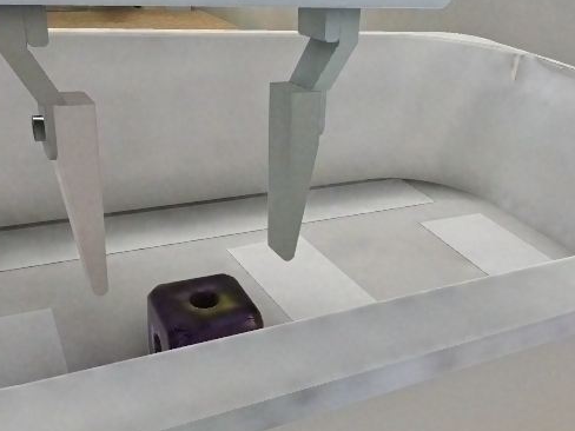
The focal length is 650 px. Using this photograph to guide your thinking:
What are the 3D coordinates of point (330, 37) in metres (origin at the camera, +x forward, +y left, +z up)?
(0.227, -0.015, 0.062)

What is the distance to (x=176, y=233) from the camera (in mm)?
366

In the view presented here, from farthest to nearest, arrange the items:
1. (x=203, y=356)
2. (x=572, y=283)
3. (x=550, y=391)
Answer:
1. (x=550, y=391)
2. (x=572, y=283)
3. (x=203, y=356)

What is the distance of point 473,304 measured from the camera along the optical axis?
142 millimetres

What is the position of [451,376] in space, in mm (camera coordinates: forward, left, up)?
(169, -43, -42)

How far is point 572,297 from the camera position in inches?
5.82

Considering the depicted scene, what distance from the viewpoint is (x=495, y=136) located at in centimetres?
43.3

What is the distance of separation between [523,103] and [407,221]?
0.361ft

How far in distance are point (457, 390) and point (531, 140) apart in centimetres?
27.6

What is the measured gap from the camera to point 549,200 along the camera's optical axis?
39.6 centimetres

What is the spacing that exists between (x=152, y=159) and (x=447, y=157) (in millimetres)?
203

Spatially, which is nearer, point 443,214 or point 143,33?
point 143,33

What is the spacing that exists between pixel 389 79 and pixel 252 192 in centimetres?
12.0

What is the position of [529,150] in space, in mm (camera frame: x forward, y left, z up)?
(411, -154, 42)

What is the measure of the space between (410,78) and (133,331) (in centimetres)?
26.1

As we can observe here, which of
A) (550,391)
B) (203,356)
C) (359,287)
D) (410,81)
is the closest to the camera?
(203,356)

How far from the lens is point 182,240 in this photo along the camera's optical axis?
1.179ft

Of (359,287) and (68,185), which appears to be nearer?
(68,185)

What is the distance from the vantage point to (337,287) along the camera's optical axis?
0.326 meters

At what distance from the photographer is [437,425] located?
0.179 metres

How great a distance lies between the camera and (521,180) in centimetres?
41.5

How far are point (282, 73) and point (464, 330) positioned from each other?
0.293m
